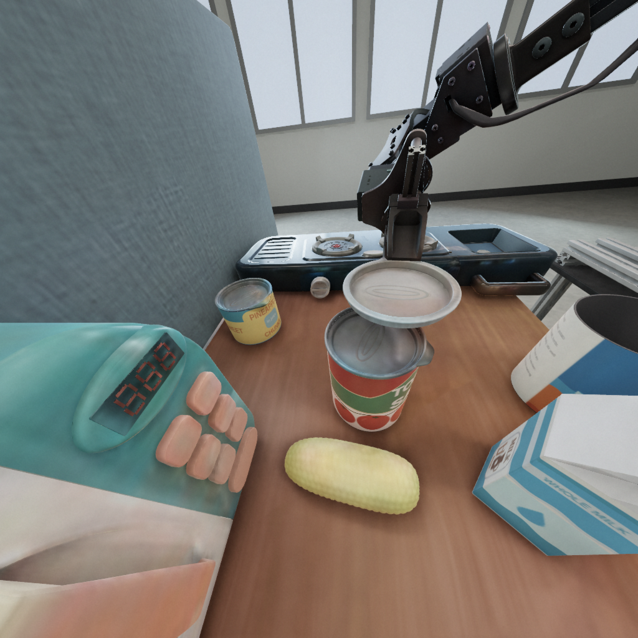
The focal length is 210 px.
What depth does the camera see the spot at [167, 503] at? 3.4 inches
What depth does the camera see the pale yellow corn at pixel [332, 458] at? 5.2 inches
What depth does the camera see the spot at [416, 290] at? 5.1 inches
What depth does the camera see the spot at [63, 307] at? 5.5 inches
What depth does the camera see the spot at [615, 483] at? 2.9 inches
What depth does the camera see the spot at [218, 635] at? 4.2 inches
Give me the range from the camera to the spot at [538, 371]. 6.3 inches
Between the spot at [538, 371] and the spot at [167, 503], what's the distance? 9.5 inches
